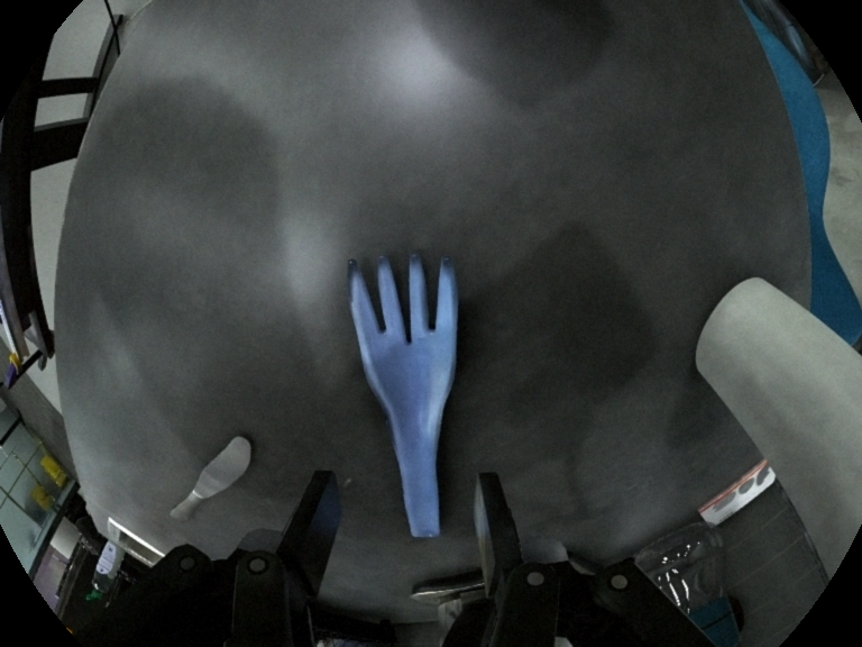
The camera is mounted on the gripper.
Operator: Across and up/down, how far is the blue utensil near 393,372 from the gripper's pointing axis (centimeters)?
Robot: Left 0.4 cm / up 4.0 cm
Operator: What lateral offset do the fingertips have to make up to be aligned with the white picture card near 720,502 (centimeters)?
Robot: Right 29.0 cm
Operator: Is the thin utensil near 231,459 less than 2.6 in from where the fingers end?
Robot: No
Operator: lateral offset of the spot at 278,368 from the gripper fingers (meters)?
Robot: Left 0.046 m
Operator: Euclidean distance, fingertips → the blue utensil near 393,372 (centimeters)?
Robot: Around 4.1 cm
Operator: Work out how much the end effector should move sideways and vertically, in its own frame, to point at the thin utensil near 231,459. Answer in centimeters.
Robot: Left 9.5 cm / down 2.2 cm
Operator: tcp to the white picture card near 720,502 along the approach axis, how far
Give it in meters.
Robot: Around 0.063 m
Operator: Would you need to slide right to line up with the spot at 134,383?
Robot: No
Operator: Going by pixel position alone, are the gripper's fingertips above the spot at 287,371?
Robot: No
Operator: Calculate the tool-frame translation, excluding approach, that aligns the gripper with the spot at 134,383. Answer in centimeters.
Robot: Left 14.4 cm / up 2.1 cm
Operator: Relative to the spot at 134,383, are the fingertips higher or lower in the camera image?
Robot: Lower
